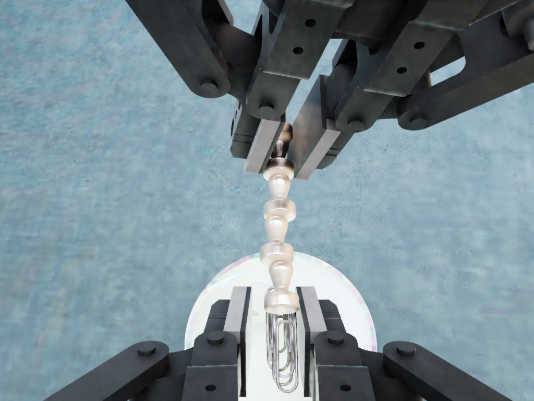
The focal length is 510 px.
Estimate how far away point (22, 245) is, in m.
0.317
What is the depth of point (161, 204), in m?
0.329
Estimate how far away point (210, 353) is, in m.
0.136
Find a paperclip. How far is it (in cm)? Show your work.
Position in the image: (293, 363)
Endpoints: (284, 319), (286, 393)
Apparent size = sqrt((286 - 284)**2 + (393 - 319)**2) = 74 px
Physical size ~ 2.3 cm
Depth = focal length * physical size / apparent size = 510 * 2.3 / 74 = 15.9 cm
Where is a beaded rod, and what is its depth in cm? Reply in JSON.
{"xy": [283, 303], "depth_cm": 15.9}
